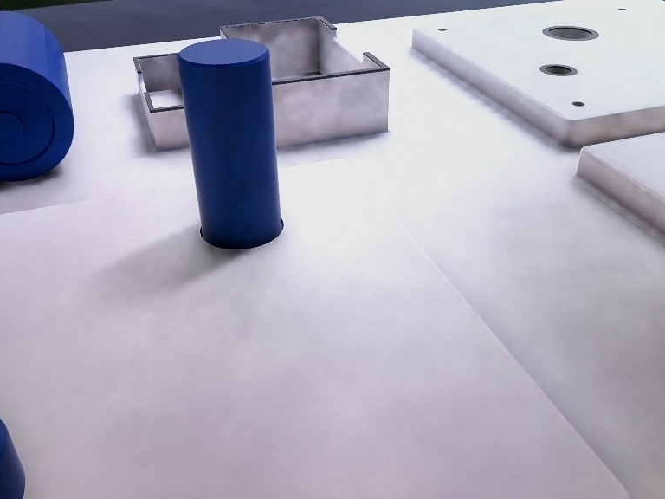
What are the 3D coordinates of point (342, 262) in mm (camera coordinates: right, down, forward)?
(2, 3, 125)

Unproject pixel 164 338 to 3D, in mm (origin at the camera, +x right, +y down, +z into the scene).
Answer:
(-27, 14, 108)

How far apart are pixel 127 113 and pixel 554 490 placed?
0.189m

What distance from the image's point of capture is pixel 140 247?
131 mm

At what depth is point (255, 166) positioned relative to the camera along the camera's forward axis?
122mm

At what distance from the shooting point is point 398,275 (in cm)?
12.1

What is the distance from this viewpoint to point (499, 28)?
0.276 metres

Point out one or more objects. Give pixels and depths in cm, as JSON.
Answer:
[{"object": "large blue cylinder", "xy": [1, 78], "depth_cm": 17.0}]

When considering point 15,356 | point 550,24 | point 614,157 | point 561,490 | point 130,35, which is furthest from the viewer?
point 130,35

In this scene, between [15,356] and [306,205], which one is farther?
[306,205]

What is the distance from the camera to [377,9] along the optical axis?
0.368 m

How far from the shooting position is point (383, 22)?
0.319m

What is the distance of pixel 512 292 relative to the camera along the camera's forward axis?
0.455ft

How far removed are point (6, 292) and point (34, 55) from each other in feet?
0.297

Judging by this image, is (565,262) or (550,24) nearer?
(565,262)

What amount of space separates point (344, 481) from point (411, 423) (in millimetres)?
13

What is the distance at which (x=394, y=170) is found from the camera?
0.187 m
